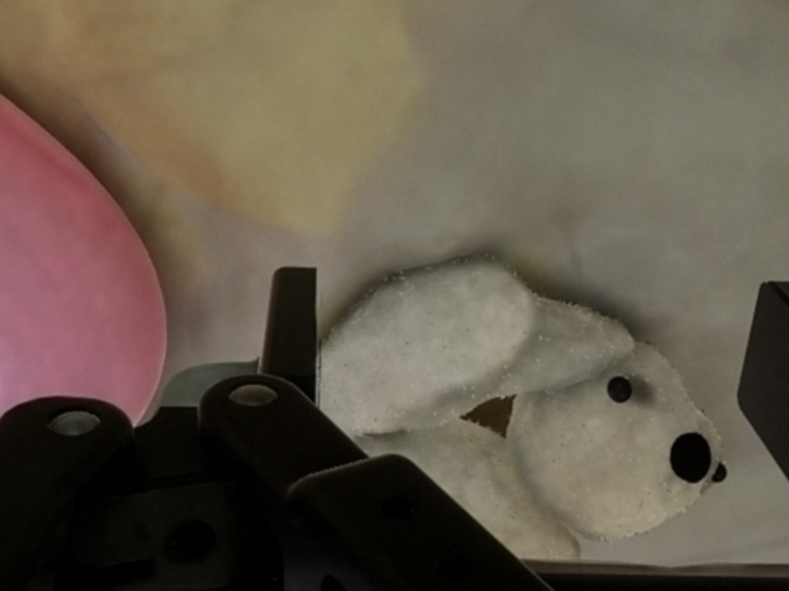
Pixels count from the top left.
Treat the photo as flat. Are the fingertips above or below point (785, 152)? below
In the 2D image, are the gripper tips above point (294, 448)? yes
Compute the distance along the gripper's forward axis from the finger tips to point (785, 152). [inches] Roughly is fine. 5 inches
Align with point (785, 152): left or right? right
